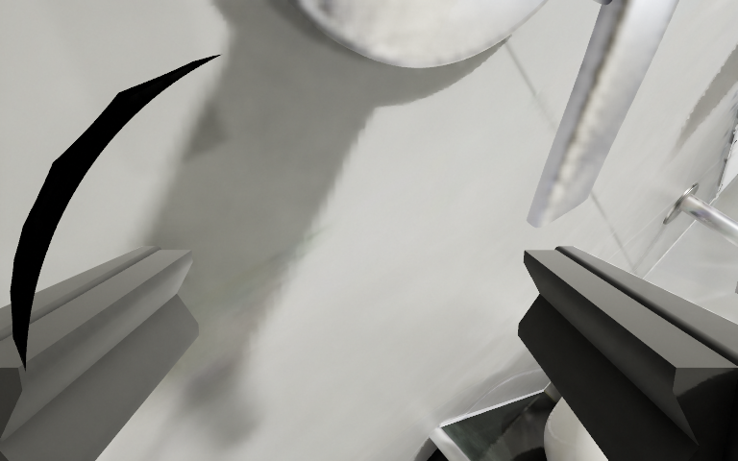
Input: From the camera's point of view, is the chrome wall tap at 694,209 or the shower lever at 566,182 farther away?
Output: the chrome wall tap
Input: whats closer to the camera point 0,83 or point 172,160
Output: point 0,83
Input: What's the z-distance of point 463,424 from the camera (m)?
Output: 0.570m
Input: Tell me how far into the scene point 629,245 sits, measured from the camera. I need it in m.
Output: 0.607m
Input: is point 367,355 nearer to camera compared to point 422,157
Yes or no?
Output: no
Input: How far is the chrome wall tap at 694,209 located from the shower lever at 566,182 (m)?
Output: 0.650m
